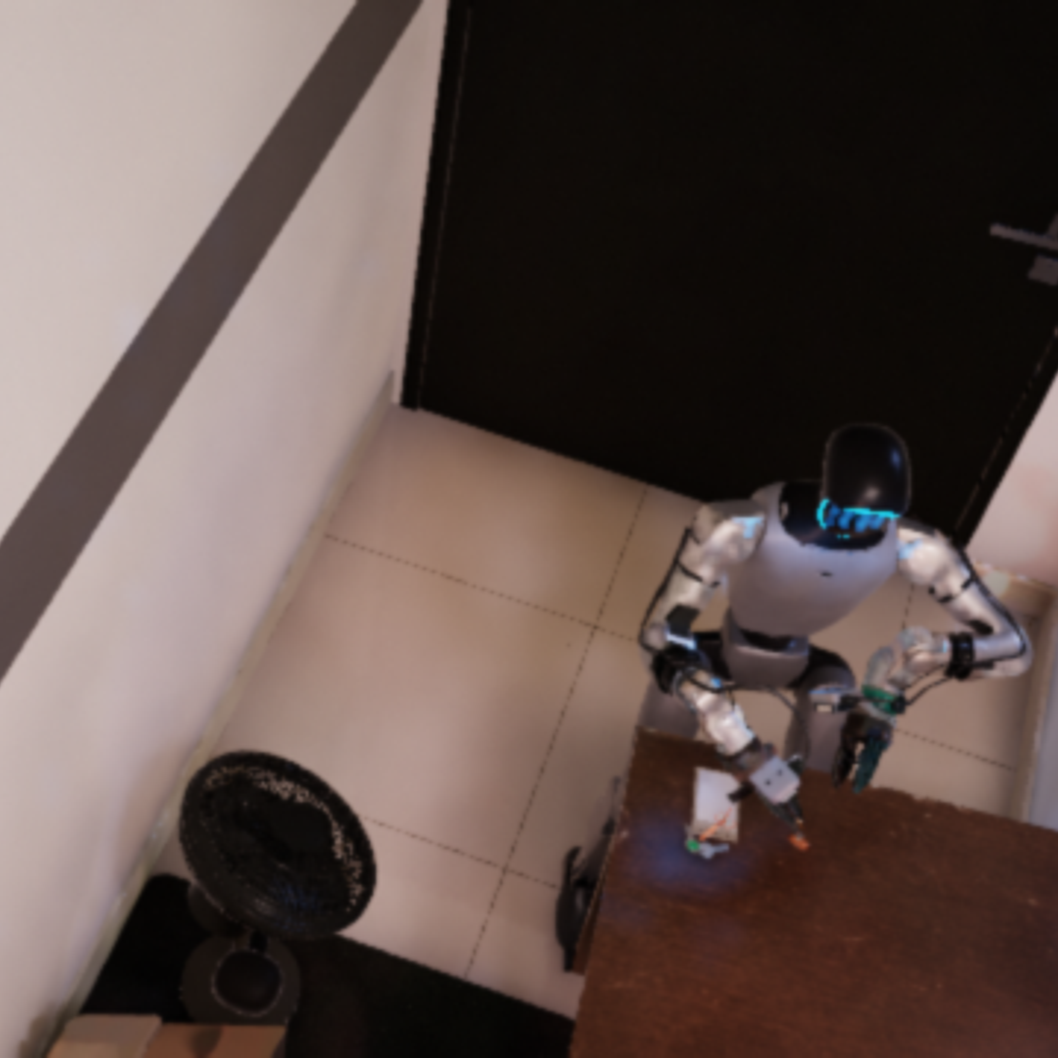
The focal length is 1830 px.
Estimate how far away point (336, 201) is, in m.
3.10
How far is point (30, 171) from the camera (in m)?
1.86
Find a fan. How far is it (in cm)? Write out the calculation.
Pixel: (248, 868)
Edge pixels: (188, 887), (376, 887)
Span in pixels = 376 - 188 = 188 px
Real span: about 30.0 cm
Distance from the camera = focal length * real span / span in pixels = 1830 * 30.0 / 188 = 292.0 cm
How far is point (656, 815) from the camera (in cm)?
266.4
